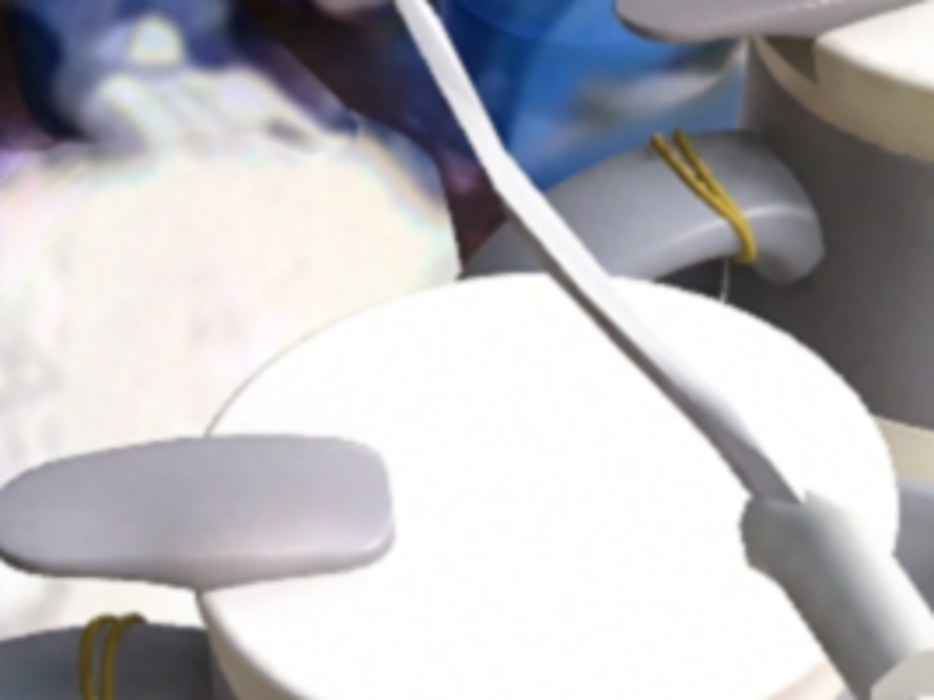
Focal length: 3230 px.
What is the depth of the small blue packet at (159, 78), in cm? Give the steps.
Physical size ≈ 5.7 cm
Edges: (94, 143), (237, 3)
Apparent size = √((237 − 94)² + (143 − 3)²) = 200 px
Distance = focal length × physical size ÷ apparent size = 3230 × 5.7 ÷ 200 = 92.1 cm
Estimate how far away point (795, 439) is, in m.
0.41
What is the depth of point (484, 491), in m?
0.41
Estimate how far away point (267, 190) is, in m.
0.85
